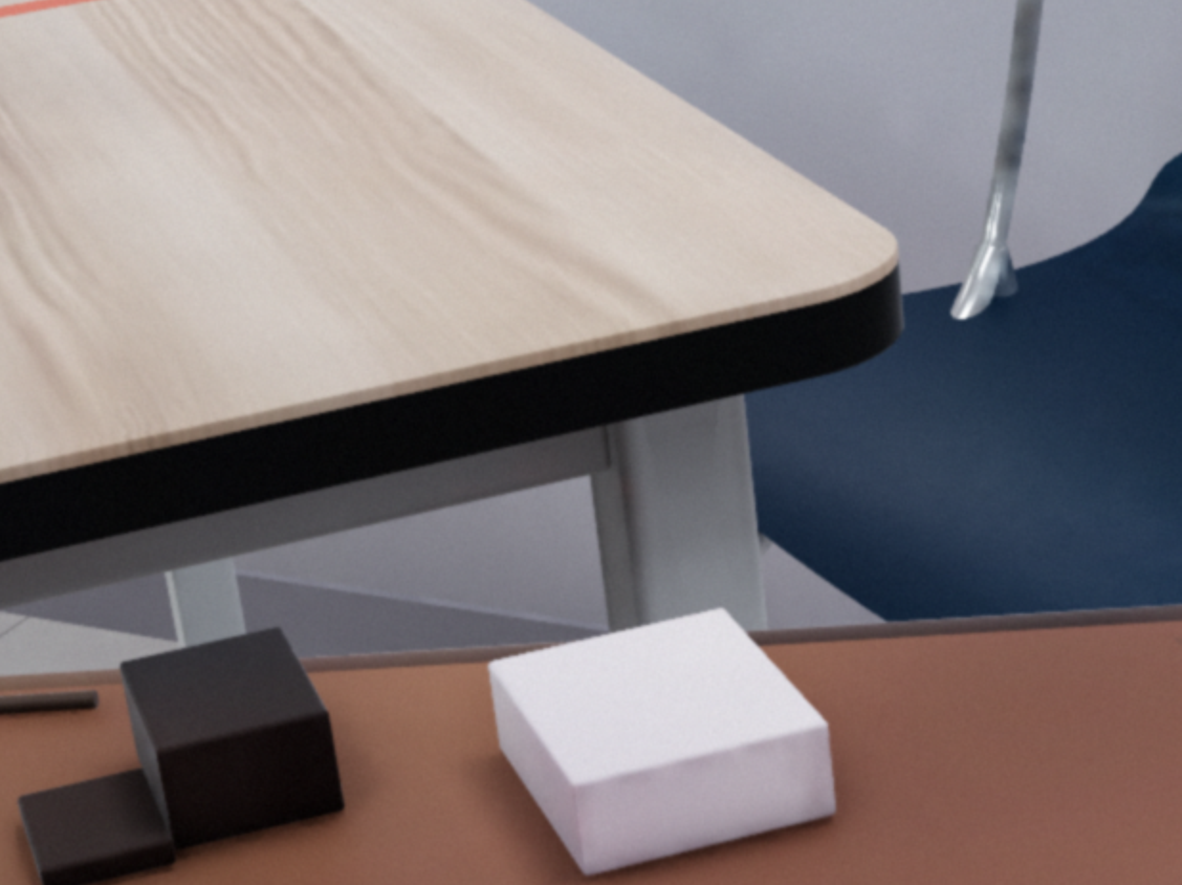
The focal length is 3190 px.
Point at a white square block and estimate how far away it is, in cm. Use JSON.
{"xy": [685, 736], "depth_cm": 53.8}
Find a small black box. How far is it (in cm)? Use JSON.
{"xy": [217, 771], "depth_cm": 55.7}
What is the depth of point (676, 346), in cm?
85.0
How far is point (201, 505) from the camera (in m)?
0.824
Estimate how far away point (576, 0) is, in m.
2.128
